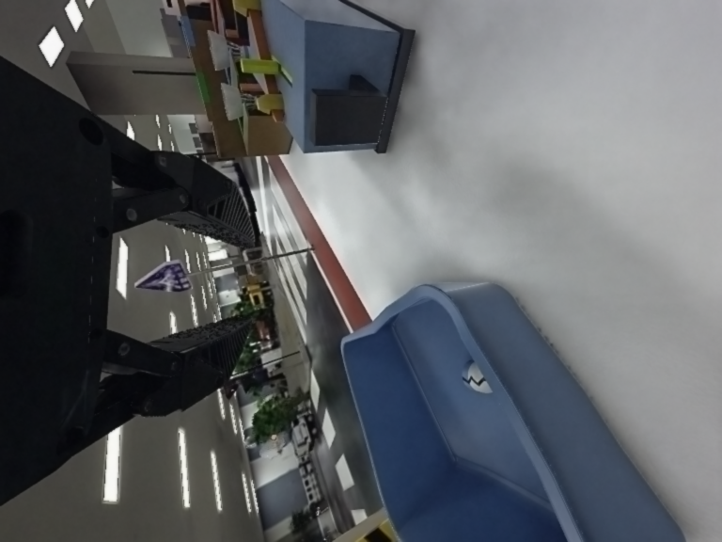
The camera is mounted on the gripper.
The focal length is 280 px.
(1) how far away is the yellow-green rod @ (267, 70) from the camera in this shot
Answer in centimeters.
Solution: Approximately 29.0 cm
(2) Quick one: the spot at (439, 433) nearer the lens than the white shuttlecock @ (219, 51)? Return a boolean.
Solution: True
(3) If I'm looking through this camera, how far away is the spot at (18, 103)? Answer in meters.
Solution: Approximately 0.050 m
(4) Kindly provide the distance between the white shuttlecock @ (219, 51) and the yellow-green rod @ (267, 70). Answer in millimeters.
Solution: Approximately 406 mm
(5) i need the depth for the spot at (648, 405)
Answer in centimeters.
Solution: Approximately 16.2 cm
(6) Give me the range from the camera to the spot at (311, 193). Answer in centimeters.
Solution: Approximately 64.2 cm
